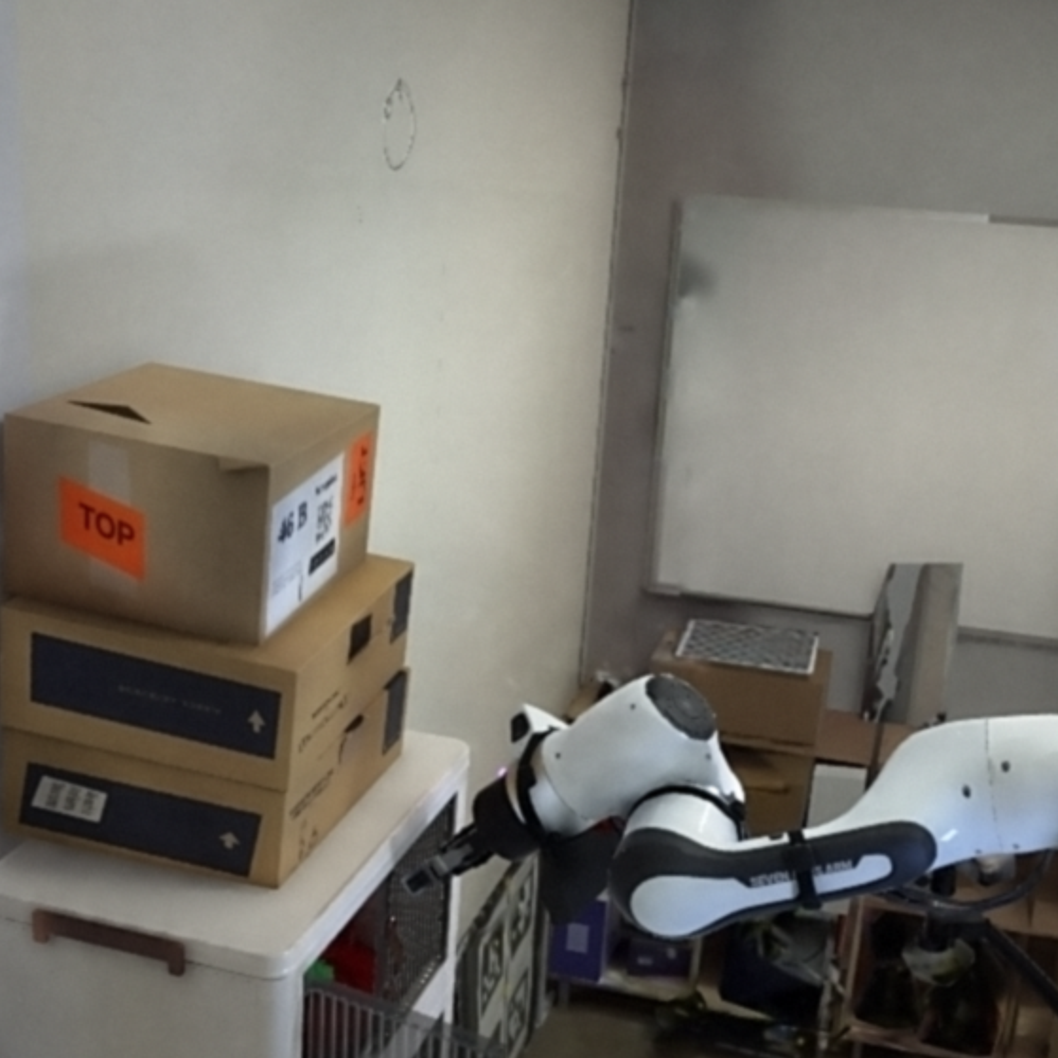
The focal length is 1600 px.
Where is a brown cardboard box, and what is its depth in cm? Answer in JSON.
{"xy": [279, 829], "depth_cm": 133.8}
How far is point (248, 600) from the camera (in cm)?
130.4
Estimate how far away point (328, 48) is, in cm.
188.2
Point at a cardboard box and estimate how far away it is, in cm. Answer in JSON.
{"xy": [193, 519], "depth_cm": 129.3}
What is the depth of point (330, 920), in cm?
134.1
